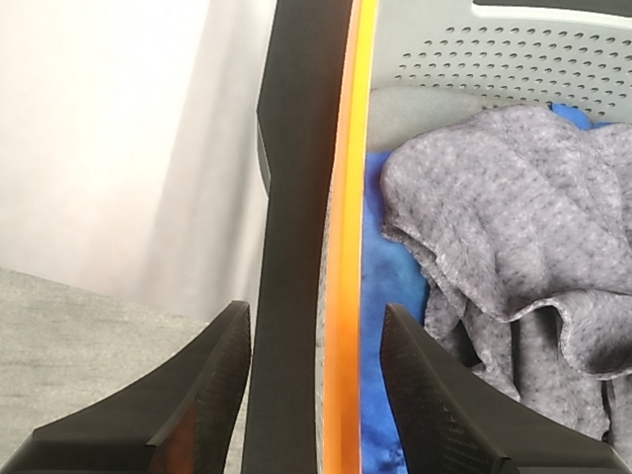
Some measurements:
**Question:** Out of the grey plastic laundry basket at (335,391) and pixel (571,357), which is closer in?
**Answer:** grey plastic laundry basket at (335,391)

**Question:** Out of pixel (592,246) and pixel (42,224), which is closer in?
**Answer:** pixel (42,224)

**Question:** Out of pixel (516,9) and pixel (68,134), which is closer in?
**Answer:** pixel (68,134)

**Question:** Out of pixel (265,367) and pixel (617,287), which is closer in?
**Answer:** pixel (617,287)

